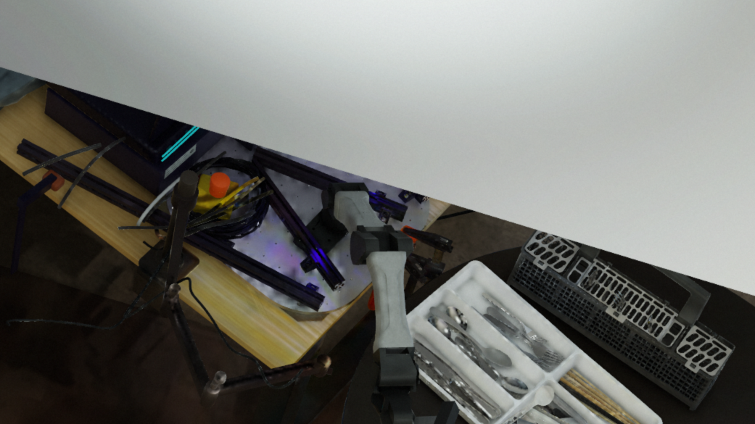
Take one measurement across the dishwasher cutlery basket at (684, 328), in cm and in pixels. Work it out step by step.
Physical size ≈ 46.2 cm
Edges: (530, 235), (723, 366)
Size in the image = √((723 - 530)² + (366 - 235)²) = 233 px
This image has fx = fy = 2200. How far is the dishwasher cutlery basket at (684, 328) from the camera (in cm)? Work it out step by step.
Distance = focal length × physical size / size in the image = 2200 × 46.2 / 233 = 436.2 cm
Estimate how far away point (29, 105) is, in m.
4.459
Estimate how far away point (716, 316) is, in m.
4.472
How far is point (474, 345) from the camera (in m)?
4.331
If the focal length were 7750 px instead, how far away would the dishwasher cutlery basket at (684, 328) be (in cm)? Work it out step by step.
Distance = focal length × physical size / size in the image = 7750 × 46.2 / 233 = 1536.7 cm
